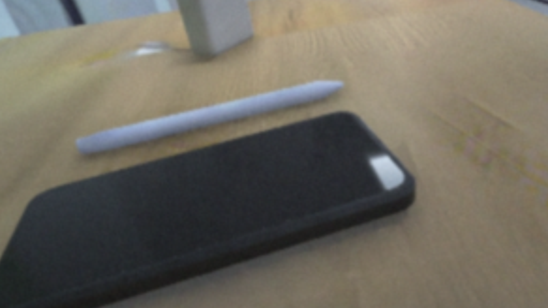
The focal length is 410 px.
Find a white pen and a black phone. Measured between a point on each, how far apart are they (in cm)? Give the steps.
White pen: pixel (124, 136), depth ≈ 23.6 cm
Black phone: pixel (338, 156), depth ≈ 17.7 cm
Difference across the image ≈ 12.4 cm
Depth difference = 23.6 − 17.7 = 5.9 cm
Distance = √(difference across the image² + depth difference²) = √(12.4² + 5.9²) = 13.7 cm
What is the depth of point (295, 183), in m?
0.17
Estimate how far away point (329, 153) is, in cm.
18.1
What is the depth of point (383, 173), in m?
0.16
